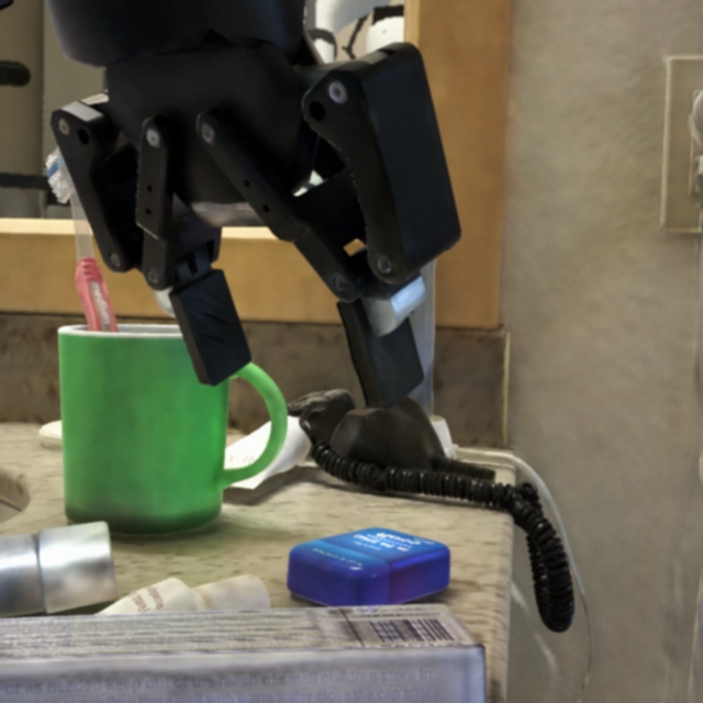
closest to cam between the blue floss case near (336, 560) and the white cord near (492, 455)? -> the blue floss case
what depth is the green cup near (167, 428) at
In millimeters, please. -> 451 mm
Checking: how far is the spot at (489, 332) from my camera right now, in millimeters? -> 712 mm
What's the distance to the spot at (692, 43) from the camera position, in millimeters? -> 698 mm
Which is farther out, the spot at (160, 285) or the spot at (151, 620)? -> the spot at (160, 285)
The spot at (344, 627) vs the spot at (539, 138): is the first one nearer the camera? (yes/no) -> yes
